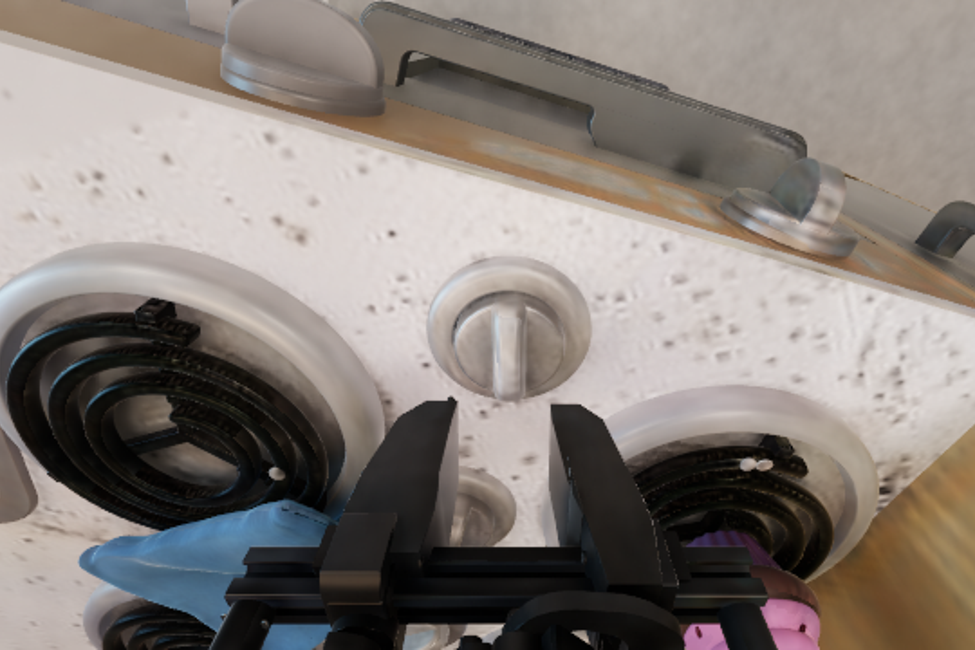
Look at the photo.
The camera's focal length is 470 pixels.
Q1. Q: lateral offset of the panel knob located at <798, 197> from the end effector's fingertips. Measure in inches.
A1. right: 4.5 inches

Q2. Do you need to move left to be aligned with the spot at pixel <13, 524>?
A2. yep

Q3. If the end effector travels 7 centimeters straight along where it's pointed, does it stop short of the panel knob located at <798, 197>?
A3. yep

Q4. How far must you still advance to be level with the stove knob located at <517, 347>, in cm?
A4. 1.9 centimeters

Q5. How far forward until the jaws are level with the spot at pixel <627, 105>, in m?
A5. 0.168 meters

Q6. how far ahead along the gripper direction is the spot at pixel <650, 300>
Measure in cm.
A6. 3.8 centimeters

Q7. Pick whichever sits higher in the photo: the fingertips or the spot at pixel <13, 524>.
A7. the fingertips

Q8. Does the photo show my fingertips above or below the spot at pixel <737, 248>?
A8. below

